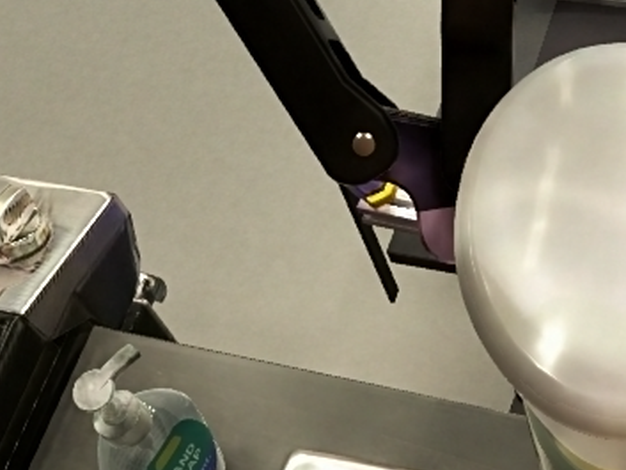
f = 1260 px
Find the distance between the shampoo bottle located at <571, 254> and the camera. 180 mm
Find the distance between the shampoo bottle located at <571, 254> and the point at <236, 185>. 1952 mm
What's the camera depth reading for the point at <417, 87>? 2131 mm
